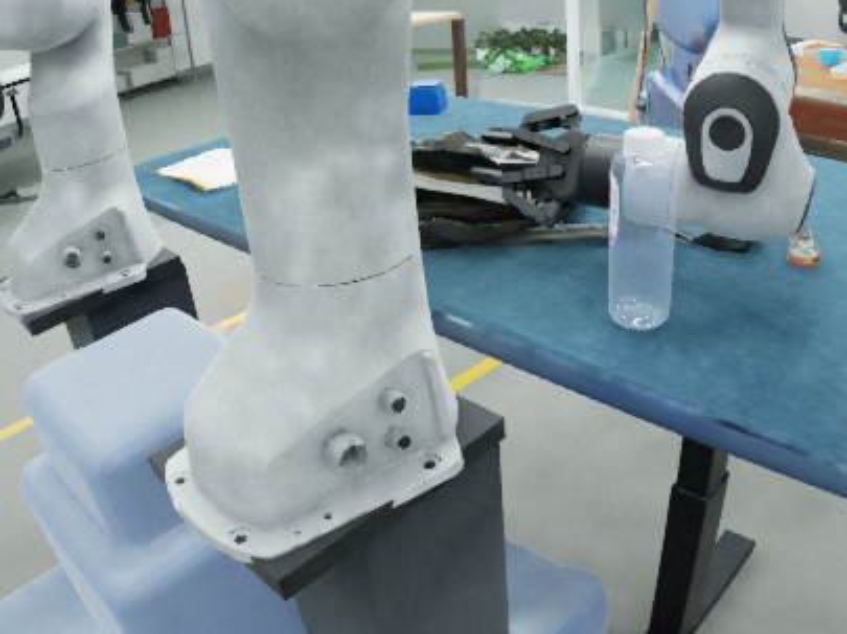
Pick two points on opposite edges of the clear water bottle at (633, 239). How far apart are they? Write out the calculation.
Physical span ≈ 5.5 cm
Endpoints: (608, 239), (672, 241)
Apparent span = √((672 - 608)² + (241 - 239)²) = 64 px
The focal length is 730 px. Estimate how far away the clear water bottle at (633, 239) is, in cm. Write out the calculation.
Distance from the camera = focal length × physical span / apparent span = 730 × 5.5 / 64 = 62.7 cm
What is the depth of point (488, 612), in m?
0.618
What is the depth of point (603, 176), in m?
0.694
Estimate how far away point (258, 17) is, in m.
0.295
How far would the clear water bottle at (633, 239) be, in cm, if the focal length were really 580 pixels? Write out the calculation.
Distance from the camera = focal length × physical span / apparent span = 580 × 5.5 / 64 = 49.8 cm
